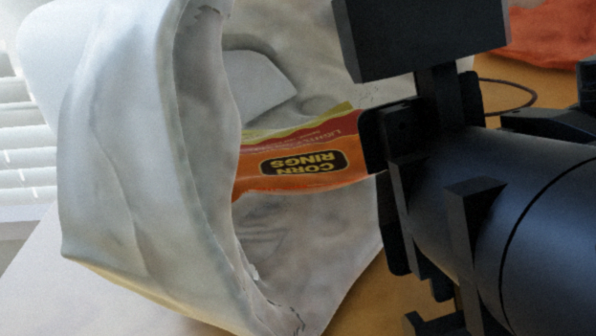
So how far away from us is the dark cord @ (525, 88) in this picture? Use centimeters.
=> 38.2 cm.
Find the real distance, not the image one, between the point at (499, 18) and the point at (363, 33). Use centimeters.
=> 4.9 cm.
I want the depth gap: how far behind the point at (121, 8) is the point at (55, 100)? Use centimeters.
=> 10.5 cm.
camera to the point at (499, 18) distance pls
Use centimeters.
=> 13.8 cm.
Length of the straight line joining the point at (55, 100) and the dark cord @ (525, 88)? Use centimeters.
=> 40.4 cm.
